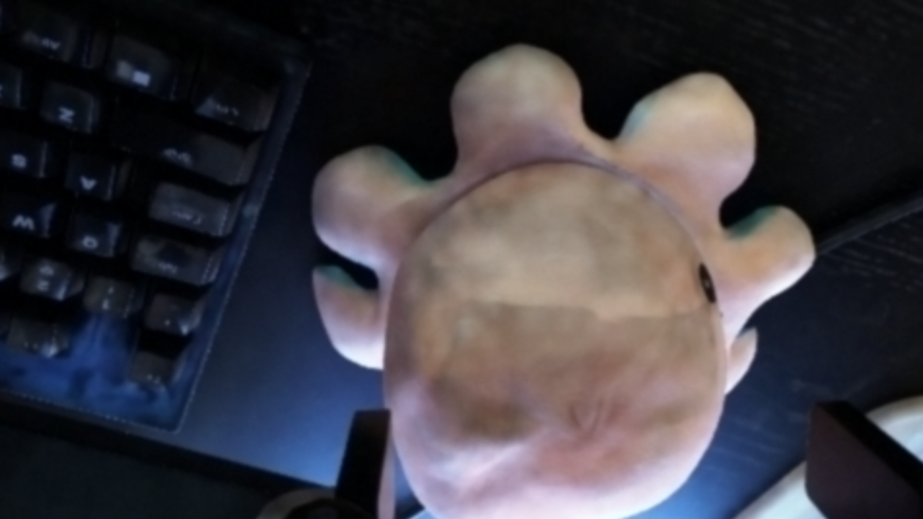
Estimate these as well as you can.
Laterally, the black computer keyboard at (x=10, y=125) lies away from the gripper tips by 6.0 inches left.
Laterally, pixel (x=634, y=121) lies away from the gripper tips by 1.1 inches right.
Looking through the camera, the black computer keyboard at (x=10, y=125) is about 8.3 inches away.
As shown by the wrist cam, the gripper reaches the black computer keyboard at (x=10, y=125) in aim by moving up.
